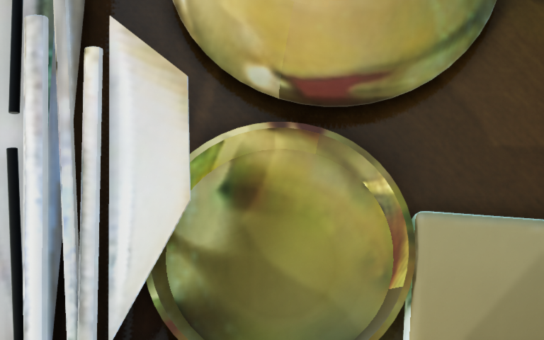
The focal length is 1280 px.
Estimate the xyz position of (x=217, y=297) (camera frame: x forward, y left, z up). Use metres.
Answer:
(0.784, 0.033, -0.078)

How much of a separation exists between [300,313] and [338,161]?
0.097 meters

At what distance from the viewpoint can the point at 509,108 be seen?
0.831 meters

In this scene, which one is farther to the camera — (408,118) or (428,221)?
(408,118)

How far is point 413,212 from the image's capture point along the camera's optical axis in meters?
0.807

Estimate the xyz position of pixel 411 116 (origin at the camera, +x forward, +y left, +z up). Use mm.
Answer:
(831, -90, 35)

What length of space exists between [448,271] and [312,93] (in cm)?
14.6

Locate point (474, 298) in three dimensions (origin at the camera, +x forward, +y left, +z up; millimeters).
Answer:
(750, -119, -75)

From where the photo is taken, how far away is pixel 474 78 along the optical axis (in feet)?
2.755

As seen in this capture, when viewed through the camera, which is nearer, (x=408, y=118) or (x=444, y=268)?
(x=444, y=268)

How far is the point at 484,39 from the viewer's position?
850mm

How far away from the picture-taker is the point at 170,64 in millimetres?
762

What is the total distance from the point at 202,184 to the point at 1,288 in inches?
5.49

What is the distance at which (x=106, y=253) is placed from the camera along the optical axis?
31.63 inches

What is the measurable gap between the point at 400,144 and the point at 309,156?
0.063 metres

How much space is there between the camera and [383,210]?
2.577 feet

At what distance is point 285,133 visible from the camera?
0.796 meters

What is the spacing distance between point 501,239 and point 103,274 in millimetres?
245

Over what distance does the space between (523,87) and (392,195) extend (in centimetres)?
13.0

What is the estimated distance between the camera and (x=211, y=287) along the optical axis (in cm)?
78.6

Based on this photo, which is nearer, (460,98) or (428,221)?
(428,221)
